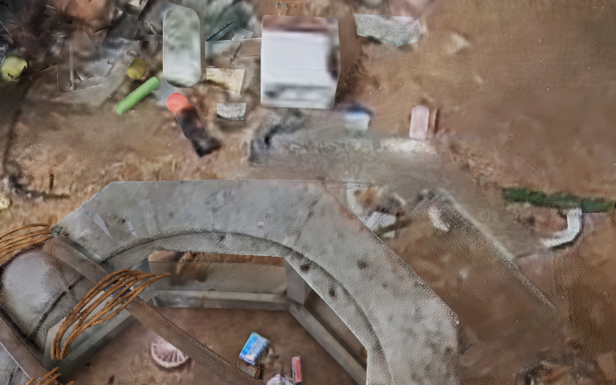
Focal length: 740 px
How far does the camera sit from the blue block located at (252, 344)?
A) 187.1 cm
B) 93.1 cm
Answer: B) 93.1 cm
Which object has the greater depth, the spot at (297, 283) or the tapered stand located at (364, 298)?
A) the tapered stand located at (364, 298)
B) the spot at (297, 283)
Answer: B) the spot at (297, 283)
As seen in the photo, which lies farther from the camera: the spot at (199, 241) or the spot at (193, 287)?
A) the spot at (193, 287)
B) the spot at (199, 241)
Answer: A) the spot at (193, 287)
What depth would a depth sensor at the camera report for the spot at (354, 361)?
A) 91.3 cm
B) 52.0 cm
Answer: A) 91.3 cm
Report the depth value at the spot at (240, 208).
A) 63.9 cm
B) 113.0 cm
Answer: A) 63.9 cm
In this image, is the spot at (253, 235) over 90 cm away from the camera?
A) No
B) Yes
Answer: A) No
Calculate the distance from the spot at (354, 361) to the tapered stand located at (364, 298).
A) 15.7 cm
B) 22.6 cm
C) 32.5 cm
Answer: C) 32.5 cm
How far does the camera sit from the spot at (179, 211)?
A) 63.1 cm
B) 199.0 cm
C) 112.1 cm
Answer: A) 63.1 cm
